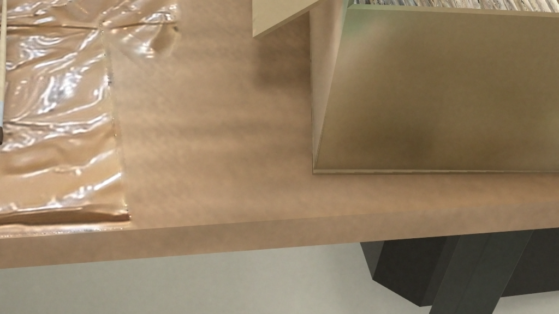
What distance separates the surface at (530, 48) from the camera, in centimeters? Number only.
61.6
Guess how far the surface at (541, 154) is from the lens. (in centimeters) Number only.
69.6
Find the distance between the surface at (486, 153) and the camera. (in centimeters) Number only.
68.9
